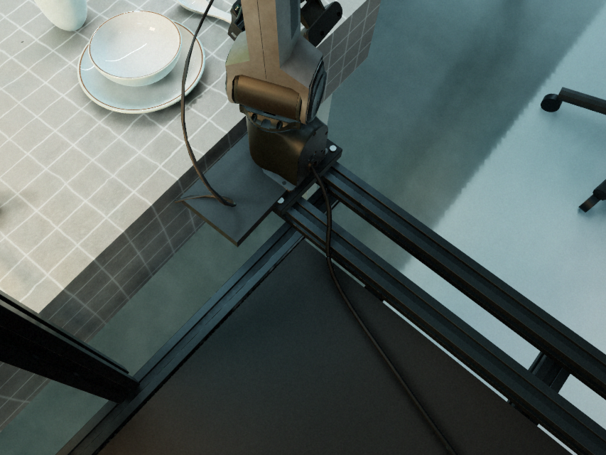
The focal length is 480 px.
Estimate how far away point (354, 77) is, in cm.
165.3
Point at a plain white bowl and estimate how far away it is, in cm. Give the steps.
Pixel: (150, 39)
Opposite edges: (88, 48), (181, 48)
Span in pixels = 181 − 88 = 93 px
Physical span ≈ 12.6 cm
Distance = focal length × physical span ÷ span in pixels = 480 × 12.6 ÷ 93 = 65.0 cm
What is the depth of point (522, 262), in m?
1.35
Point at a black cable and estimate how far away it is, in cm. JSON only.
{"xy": [365, 330], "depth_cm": 56.8}
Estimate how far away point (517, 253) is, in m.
1.36
